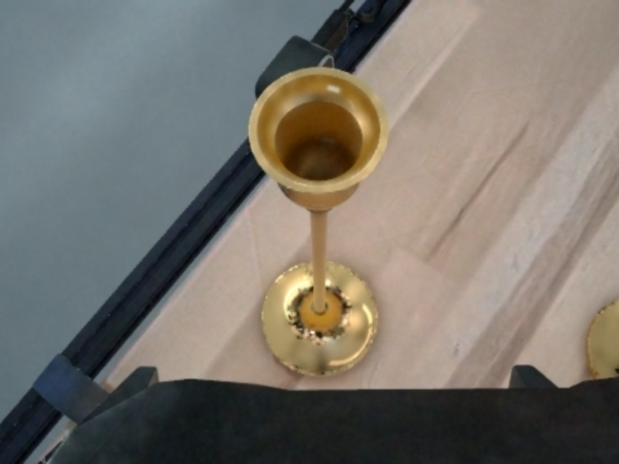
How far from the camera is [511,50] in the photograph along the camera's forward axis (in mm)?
435

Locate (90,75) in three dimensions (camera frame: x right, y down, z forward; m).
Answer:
(-0.471, -0.337, 1.394)

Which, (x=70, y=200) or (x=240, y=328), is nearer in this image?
(x=240, y=328)

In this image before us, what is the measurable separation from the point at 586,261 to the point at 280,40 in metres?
1.137

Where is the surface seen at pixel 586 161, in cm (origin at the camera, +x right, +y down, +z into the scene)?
(17.4, -4.4, 40.9)

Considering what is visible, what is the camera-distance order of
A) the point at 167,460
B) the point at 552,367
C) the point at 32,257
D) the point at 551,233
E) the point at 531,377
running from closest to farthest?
the point at 167,460 → the point at 531,377 → the point at 552,367 → the point at 551,233 → the point at 32,257

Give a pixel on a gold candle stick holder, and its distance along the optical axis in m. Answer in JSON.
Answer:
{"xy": [321, 333], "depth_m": 0.363}

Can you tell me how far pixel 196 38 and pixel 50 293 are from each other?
0.623 m

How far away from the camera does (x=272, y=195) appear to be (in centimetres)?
40.6

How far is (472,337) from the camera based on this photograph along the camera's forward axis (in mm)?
377

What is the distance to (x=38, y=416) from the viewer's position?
36.5 centimetres

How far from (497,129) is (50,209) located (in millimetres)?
1090

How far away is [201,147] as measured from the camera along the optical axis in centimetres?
133.8

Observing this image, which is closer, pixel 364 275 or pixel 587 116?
pixel 364 275

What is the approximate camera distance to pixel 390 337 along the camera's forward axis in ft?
1.238

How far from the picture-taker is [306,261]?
39.2 centimetres

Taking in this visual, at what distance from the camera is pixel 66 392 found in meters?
0.361

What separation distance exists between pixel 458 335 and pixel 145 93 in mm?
1149
